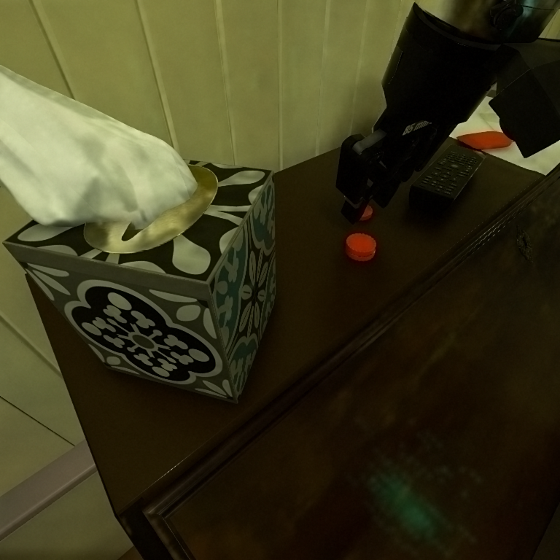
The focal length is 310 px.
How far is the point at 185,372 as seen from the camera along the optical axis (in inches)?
8.46

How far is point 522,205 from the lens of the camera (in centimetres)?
42.3

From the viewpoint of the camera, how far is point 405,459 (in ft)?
0.916

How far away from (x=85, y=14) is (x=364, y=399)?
0.403m

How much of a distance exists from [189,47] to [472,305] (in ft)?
1.348

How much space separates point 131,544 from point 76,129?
1258 millimetres

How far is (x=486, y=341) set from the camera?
35.0 centimetres

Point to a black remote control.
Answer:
(458, 160)

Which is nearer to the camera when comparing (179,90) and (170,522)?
(170,522)

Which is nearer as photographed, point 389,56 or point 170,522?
point 170,522

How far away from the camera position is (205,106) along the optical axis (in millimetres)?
375

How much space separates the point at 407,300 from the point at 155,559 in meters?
0.277

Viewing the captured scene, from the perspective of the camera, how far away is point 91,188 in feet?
0.510

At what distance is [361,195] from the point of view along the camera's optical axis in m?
0.282

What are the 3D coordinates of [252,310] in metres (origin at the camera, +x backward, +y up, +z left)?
(-0.222, -0.022, 0.019)

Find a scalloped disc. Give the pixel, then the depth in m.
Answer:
[354, 246], 0.337 m

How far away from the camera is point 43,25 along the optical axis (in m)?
0.256

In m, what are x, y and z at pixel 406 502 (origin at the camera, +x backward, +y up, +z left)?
(-0.275, -0.195, -0.111)

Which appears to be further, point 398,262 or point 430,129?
point 398,262

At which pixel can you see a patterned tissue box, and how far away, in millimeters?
(173, 302), 154 millimeters
